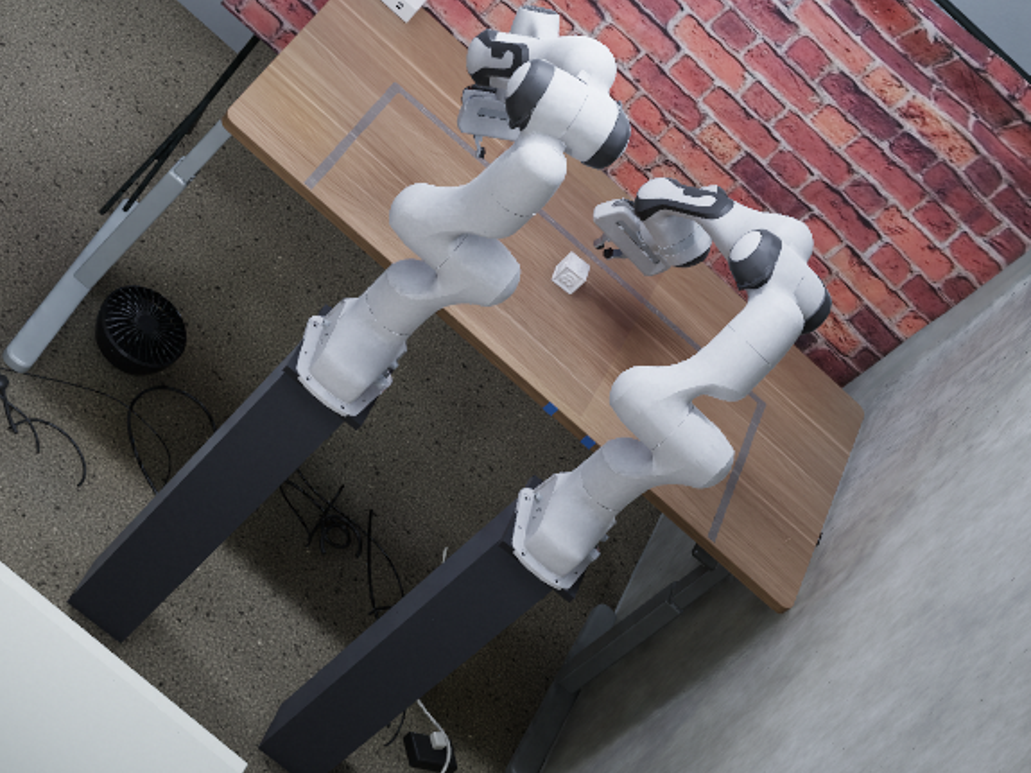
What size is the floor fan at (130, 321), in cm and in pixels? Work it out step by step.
True span ≈ 20.5 cm
Edge pixels: (106, 297), (171, 363)
Span in pixels = √((171 − 106)² + (363 − 297)²) = 93 px
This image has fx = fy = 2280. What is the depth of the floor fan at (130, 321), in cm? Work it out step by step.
Depth = focal length × true span ÷ span in pixels = 2280 × 20.5 ÷ 93 = 502.6 cm
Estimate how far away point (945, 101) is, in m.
4.595
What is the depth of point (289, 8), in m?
4.942
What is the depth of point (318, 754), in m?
4.711
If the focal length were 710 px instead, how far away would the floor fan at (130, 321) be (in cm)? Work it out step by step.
Depth = focal length × true span ÷ span in pixels = 710 × 20.5 ÷ 93 = 156.5 cm
